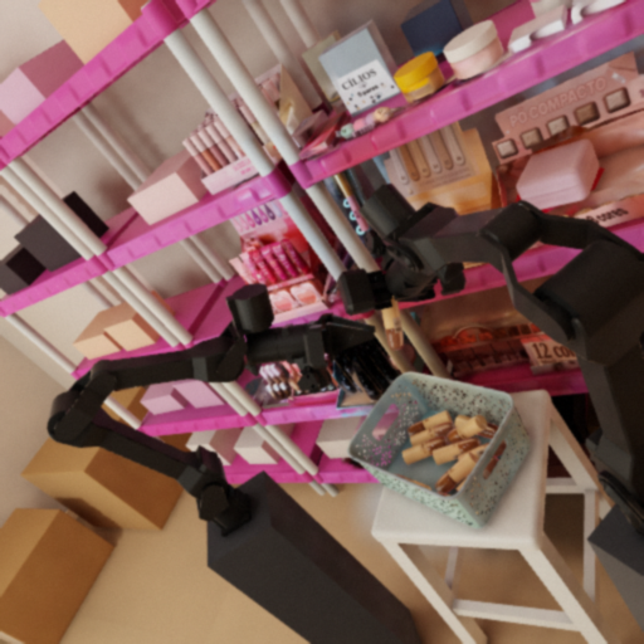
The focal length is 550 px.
Question: What's the z-distance of the white stool @ x=515, y=530 from the camera (cm)?
Answer: 85.4

Question: How much extra distance from the camera does the surface at x=379, y=628 have compared with the pale pink case @ x=559, y=177 (cm)?
Answer: 30.7

Question: Which has more distance from the camera: the surface at x=69, y=632 or the pale mint-green basket @ x=511, y=419?
Answer: surface at x=69, y=632

Question: How far do you reckon the white stool @ x=515, y=530 is from the pale mint-green basket @ x=511, y=419 (cm)?
Answer: 16.9

Question: What's the range from the camera to the surface at x=517, y=546 (cm)?
Answer: 85.1

Question: Say the depth of the surface at x=61, y=77. [cm]
Answer: 111.4

